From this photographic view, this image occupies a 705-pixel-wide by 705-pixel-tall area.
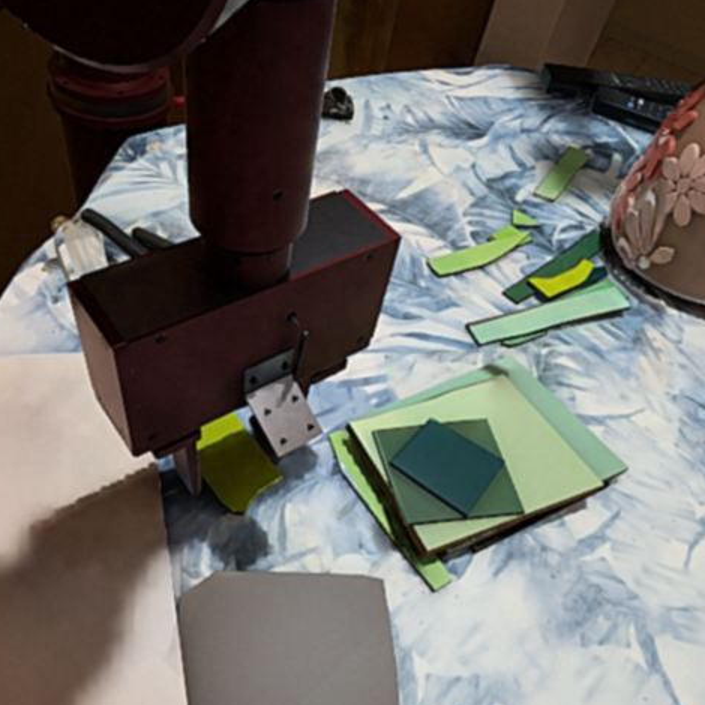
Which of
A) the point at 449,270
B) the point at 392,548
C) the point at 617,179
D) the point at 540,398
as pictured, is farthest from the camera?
the point at 617,179

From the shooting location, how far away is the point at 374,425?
15.80 inches

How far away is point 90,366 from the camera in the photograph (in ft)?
0.883

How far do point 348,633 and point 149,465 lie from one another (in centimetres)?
15.0

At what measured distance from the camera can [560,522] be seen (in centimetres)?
40.4

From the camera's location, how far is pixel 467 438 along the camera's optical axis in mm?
399

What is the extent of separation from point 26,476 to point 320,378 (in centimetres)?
17.8

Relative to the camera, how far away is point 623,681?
34.0 centimetres

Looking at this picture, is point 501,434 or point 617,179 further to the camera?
point 617,179

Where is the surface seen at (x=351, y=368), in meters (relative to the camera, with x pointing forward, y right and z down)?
(0.462, -0.002, 0.013)

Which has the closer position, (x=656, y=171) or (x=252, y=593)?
(x=252, y=593)

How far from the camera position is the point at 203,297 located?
0.812ft

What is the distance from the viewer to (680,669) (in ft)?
1.153

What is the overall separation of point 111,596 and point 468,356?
12.22 inches

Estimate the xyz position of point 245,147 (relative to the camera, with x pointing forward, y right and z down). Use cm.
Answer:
(20.8, -3.5, -6.5)

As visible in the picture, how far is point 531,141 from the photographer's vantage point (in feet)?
2.432

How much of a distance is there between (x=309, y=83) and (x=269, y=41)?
2.0 centimetres
